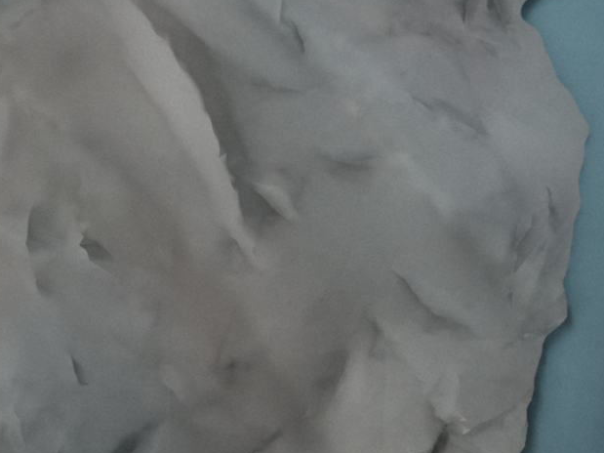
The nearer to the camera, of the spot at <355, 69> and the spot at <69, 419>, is the spot at <69, 419>.
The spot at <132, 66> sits 5 inches from the camera.
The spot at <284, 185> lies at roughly 5 inches from the camera.
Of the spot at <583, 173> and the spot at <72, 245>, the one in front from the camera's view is the spot at <72, 245>.
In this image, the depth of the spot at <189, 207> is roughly 5 inches.
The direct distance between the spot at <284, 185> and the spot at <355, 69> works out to 1 inch.
